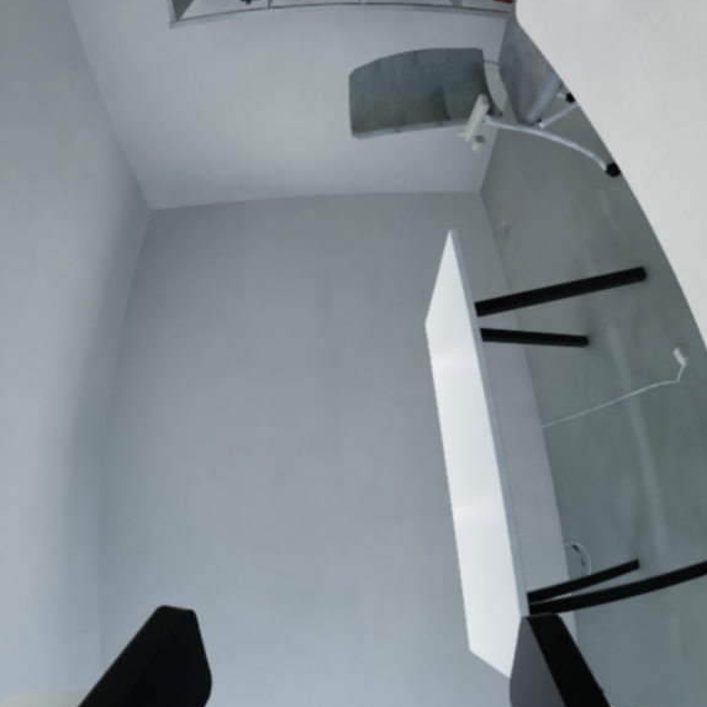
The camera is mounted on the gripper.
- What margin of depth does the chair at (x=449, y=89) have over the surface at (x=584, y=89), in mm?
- around 900 mm
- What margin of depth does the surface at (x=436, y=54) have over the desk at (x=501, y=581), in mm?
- around 371 mm
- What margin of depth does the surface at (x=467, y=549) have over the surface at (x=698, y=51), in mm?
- around 1095 mm
